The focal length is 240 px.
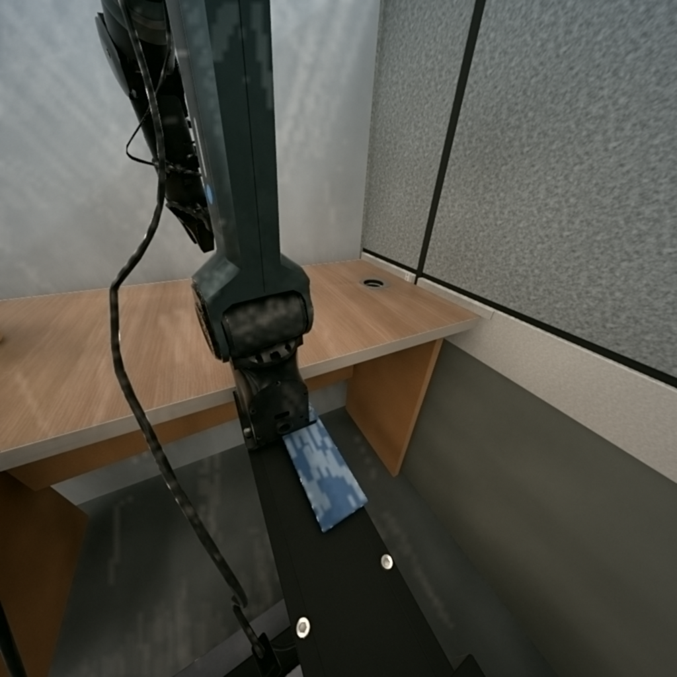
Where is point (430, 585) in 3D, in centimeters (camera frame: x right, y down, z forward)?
(26.6, 71.7, 70.2)

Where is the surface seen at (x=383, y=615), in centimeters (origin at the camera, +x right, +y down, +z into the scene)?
(3.1, 18.9, 16.5)

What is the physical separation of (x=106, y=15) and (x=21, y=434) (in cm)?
41.8

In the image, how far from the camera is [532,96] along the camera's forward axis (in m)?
0.365

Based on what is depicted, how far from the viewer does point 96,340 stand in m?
0.396

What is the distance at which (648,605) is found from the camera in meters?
0.396

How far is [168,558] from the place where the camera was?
2.402 feet

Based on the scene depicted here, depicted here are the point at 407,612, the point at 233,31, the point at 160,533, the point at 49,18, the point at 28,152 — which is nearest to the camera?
the point at 233,31

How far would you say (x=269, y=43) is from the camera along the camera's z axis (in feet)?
0.392

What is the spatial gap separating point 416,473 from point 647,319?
2.548 feet

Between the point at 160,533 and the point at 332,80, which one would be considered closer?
the point at 332,80

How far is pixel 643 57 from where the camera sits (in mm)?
277

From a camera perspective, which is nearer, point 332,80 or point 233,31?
point 233,31

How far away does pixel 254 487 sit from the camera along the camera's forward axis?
0.904 m

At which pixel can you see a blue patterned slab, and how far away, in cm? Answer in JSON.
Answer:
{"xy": [328, 486], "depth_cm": 22.6}

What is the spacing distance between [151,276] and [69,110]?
29.9 cm

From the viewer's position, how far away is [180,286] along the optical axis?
0.589 m

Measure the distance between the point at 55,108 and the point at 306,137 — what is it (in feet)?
1.483
